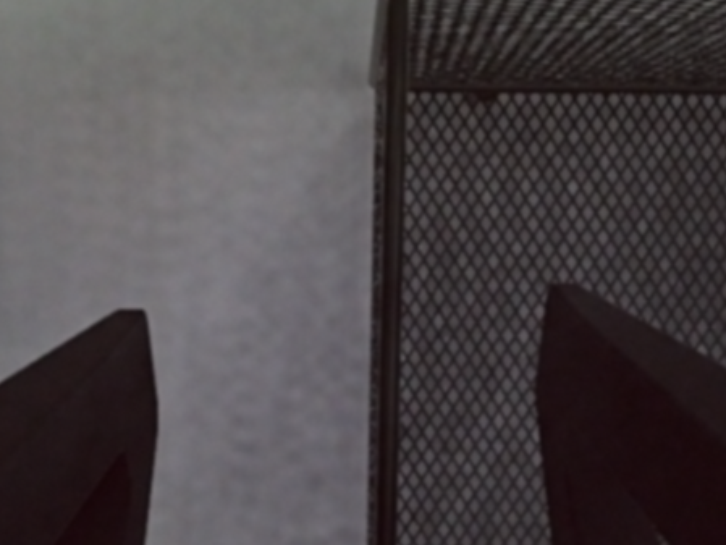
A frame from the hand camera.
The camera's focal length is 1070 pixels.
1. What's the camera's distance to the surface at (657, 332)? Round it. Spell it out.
Eight centimetres
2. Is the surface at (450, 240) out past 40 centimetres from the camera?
No
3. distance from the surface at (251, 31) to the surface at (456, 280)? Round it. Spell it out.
Eight centimetres
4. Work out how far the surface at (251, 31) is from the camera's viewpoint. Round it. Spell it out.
Twenty-seven centimetres
